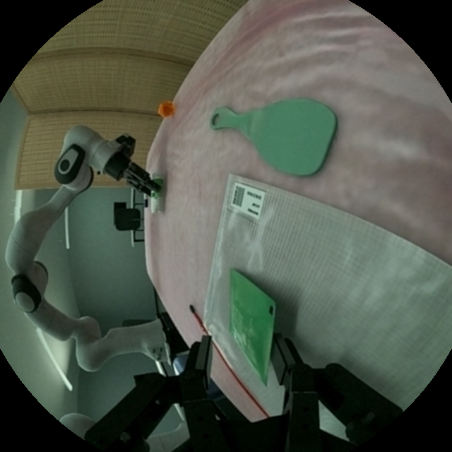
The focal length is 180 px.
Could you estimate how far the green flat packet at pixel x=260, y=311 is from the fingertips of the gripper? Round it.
about 0.03 m
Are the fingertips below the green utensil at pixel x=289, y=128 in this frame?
yes
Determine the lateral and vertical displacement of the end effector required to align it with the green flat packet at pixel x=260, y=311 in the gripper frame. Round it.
right 0.01 m, then up 0.03 m
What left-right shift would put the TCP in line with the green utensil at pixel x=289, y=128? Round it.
right 0.04 m
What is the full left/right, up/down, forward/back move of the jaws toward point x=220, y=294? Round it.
left 0.02 m, then up 0.00 m, then forward 0.09 m
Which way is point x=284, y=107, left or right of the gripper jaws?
right
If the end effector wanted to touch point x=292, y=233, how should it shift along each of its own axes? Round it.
right 0.04 m, then up 0.08 m, then forward 0.02 m
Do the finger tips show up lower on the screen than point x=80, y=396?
no
